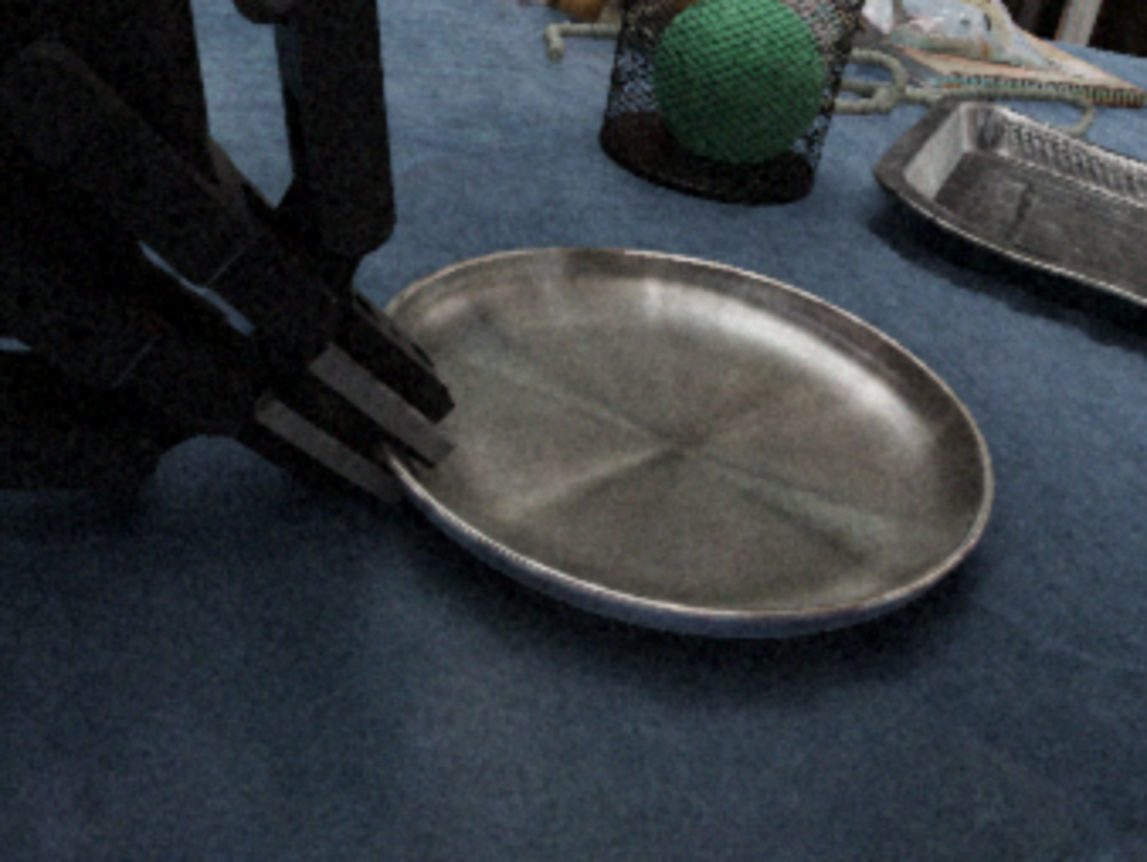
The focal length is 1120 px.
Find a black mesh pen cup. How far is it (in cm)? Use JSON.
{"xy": [785, 184], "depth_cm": 39.3}
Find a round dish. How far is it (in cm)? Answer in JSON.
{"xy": [666, 483], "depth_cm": 23.0}
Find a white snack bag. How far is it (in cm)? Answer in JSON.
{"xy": [982, 22], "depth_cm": 62.1}
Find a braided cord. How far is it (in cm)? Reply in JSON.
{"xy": [928, 96], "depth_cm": 55.0}
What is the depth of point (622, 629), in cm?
19.1
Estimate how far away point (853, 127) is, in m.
0.49
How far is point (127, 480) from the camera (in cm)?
17.2
